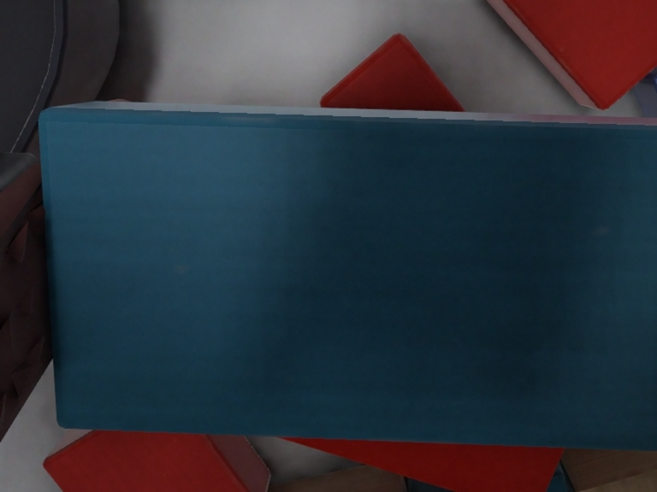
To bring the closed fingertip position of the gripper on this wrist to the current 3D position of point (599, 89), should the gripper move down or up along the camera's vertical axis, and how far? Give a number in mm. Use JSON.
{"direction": "up", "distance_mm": 25}

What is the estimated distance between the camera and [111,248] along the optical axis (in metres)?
0.065

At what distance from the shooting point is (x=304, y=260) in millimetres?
65

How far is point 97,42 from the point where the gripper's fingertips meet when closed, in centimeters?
6.2

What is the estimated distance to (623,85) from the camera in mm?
114

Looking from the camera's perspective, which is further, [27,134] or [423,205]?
[27,134]

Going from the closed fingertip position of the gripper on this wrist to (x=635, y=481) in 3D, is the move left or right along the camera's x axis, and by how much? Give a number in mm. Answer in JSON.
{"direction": "right", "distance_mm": 49}

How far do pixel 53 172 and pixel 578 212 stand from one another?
45 millimetres

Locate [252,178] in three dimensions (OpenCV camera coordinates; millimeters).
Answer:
(-6, -6, 63)

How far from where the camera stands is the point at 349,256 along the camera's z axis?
6.5cm

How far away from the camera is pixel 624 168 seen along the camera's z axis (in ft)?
0.205

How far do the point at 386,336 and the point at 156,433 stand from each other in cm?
8.0

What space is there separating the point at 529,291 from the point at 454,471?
0.197 feet

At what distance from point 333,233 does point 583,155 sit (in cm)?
2.2

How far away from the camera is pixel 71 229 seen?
0.065 meters

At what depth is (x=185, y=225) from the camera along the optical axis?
0.064 metres

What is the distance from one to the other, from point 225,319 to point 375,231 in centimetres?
1.5

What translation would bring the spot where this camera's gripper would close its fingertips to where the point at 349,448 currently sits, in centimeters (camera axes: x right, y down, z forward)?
(-0.1, 3.1, 4.3)

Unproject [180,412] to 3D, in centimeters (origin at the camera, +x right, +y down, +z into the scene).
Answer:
(-1.4, 1.5, 6.9)

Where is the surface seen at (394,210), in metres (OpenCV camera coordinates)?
(0.006, -0.003, 0.064)

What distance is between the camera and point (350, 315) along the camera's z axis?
66 mm

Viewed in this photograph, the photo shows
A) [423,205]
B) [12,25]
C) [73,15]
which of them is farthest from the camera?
[12,25]

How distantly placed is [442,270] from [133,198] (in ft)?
0.089

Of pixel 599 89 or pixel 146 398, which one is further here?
pixel 599 89

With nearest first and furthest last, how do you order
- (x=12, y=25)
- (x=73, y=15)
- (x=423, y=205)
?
(x=423, y=205)
(x=73, y=15)
(x=12, y=25)

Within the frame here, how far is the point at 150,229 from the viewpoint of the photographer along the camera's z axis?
0.065 metres
